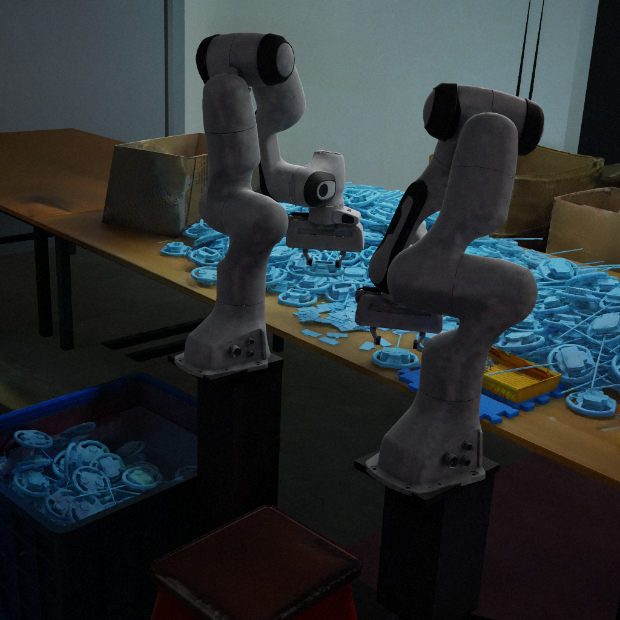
1. Tell me the distance from the viewpoint to the blue foam mat at <491, 410>. Reply in plain English.
About 1.83 meters.
2. What's the range from the camera to the spot at <392, 468>? Reply in plain English.
Approximately 1.54 meters.
3. Tell me the distance between the camera and the steering wheel at <602, 403>. Reply in plain English.
Estimated at 1.86 meters.
4. Report the depth value at the spot at <404, 274>. Reply in plain English.
Around 1.51 meters.
